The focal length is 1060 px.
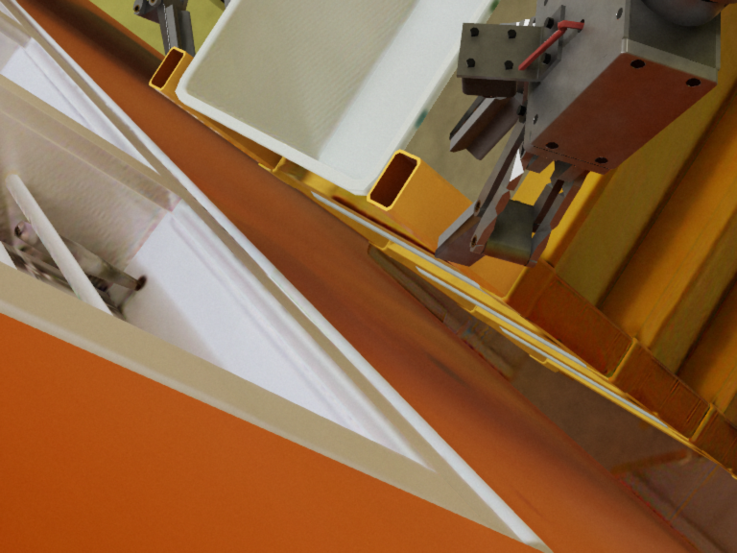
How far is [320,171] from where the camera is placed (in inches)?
24.32

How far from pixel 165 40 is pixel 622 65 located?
51.7 centimetres

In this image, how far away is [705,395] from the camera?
864mm

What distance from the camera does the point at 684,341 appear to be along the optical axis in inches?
34.72

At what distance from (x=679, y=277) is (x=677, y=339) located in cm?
12.2

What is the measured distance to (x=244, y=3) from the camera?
29.67 inches

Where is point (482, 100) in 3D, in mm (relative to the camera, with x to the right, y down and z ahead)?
(59, -92, 549)

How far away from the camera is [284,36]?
0.78 m

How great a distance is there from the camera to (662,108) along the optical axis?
402mm

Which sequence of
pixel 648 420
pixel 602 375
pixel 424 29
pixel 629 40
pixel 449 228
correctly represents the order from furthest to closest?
pixel 648 420 → pixel 424 29 → pixel 602 375 → pixel 449 228 → pixel 629 40

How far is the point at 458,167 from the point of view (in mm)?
638

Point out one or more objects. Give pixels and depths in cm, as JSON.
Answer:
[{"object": "yellow post", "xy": [402, 184], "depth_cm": 58.9}]

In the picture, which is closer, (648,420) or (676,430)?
(676,430)

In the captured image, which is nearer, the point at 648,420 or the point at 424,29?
the point at 424,29

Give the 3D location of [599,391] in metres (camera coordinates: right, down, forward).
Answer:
(0.240, 0.119, 1.097)

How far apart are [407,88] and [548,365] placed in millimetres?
463

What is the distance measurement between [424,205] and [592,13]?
0.19 meters

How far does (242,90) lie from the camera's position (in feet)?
2.54
